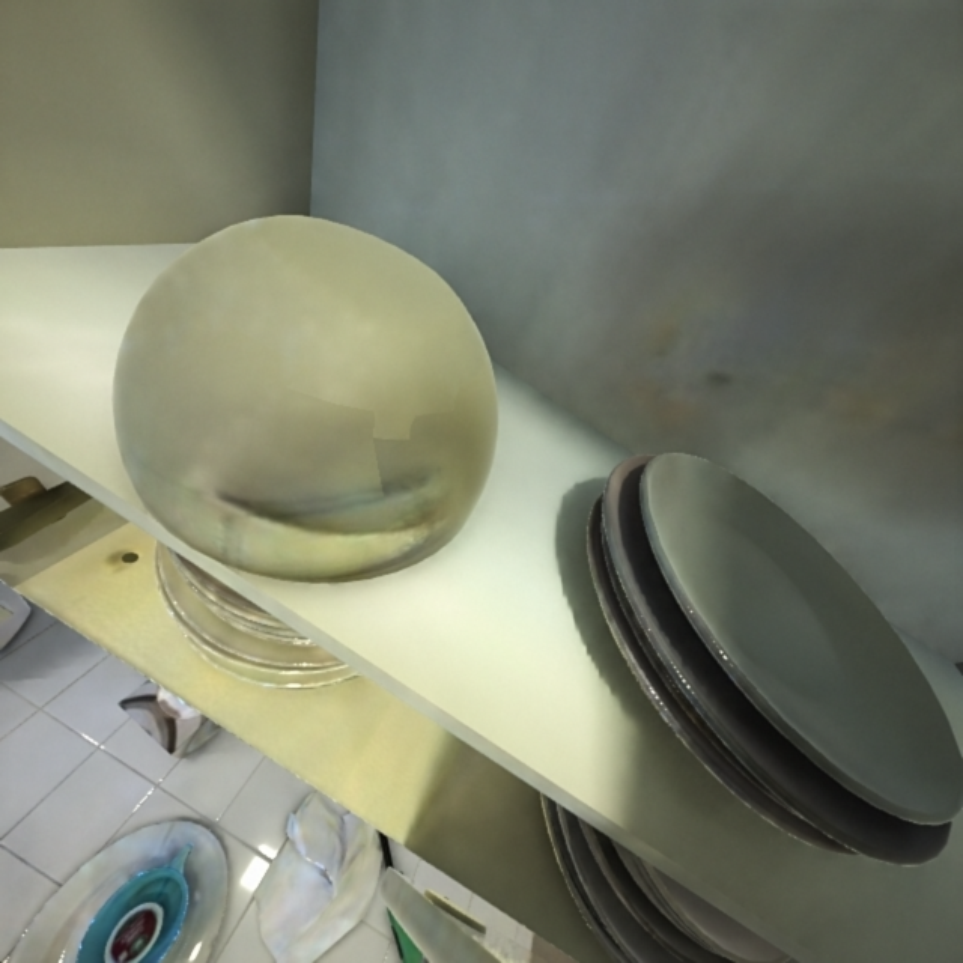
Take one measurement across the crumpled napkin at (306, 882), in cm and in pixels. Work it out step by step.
Real span: about 16.9 cm
Endpoints: (271, 866), (367, 909)
Span in pixels = sqrt((367 - 271)^2 + (909 - 866)^2) = 105 px
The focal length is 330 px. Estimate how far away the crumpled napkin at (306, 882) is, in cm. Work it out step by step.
Depth = focal length * real span / span in pixels = 330 * 16.9 / 105 = 53.1 cm
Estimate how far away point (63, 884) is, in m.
0.429
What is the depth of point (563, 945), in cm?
25.5
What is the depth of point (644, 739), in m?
0.138
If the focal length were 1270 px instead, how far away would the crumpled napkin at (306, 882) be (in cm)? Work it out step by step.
Depth = focal length * real span / span in pixels = 1270 * 16.9 / 105 = 204.4 cm
